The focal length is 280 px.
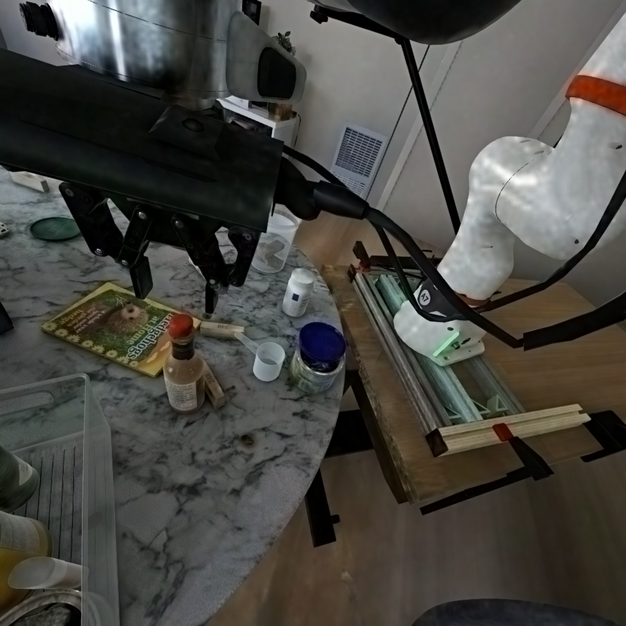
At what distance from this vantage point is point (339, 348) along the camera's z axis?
494mm

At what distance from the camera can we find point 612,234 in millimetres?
338

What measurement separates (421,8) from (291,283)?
18.44 inches

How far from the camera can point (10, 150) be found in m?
0.099

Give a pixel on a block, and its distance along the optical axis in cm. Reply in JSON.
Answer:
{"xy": [230, 332], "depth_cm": 50.8}

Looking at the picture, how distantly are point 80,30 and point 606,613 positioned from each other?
1.931m

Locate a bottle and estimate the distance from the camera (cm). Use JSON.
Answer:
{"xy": [187, 397], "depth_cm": 37.7}

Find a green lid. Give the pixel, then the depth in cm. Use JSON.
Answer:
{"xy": [48, 225], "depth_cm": 59.0}

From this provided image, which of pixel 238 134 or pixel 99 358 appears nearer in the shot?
pixel 238 134

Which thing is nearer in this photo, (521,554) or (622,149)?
(622,149)

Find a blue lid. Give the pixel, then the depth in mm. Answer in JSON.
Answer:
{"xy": [311, 341], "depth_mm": 488}

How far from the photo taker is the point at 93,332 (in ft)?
1.479

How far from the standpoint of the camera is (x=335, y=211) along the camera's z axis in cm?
11.7

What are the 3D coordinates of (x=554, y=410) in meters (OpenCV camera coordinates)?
(0.521, 0.210, 0.609)

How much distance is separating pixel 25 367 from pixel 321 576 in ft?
3.305

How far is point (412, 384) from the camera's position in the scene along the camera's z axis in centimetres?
55.7

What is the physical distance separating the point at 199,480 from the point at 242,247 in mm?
312

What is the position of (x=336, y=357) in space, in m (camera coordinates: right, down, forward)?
(0.040, 0.075, 0.478)

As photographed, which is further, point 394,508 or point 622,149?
point 394,508

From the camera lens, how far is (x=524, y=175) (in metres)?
0.390

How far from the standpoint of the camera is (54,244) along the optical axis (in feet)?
1.859
